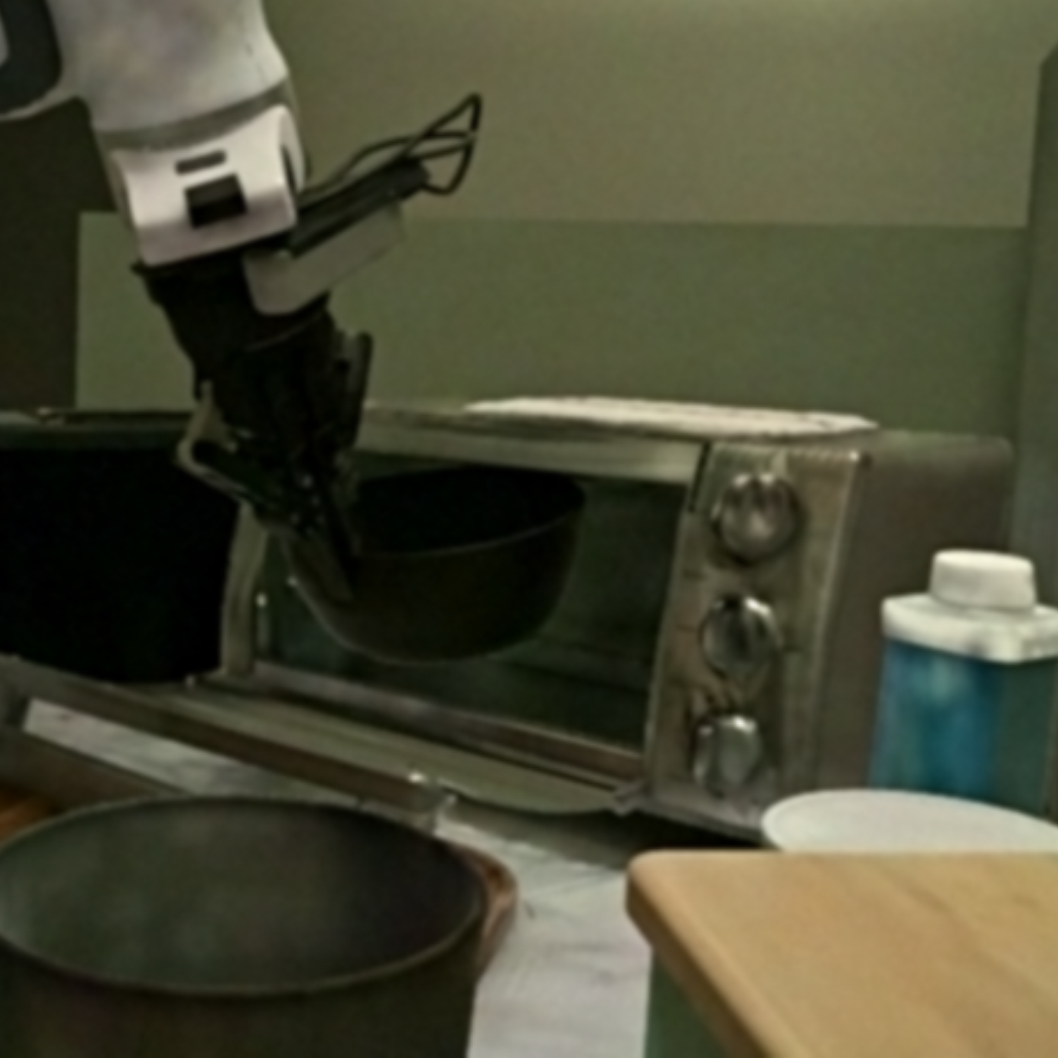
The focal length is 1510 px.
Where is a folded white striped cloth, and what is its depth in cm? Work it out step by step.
Location: (642, 413)
Endpoints: (477, 404), (861, 432)
Apparent span = √((861 − 477)² + (432 − 404)²) = 385 px
Physical span ≈ 21.0 cm
Distance = focal length × physical span / apparent span = 1510 × 21.0 / 385 = 82.4 cm
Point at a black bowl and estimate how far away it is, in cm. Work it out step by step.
Location: (505, 575)
Endpoints: (291, 574), (578, 558)
Apparent span = √((578 − 291)² + (574 − 558)²) = 287 px
Physical span ≈ 15.0 cm
Distance = focal length × physical span / apparent span = 1510 × 15.0 / 287 = 78.9 cm
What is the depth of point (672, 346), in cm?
117.4
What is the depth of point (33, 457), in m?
0.981
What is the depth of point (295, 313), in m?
0.671
